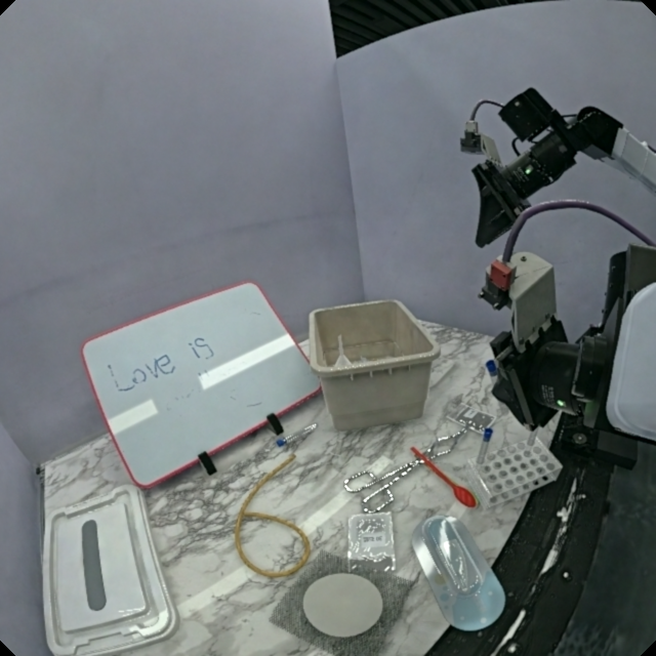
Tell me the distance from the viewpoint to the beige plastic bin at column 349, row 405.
50.5 cm.

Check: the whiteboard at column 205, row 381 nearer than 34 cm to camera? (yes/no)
No.

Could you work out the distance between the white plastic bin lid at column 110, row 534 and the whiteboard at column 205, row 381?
32.6 cm.

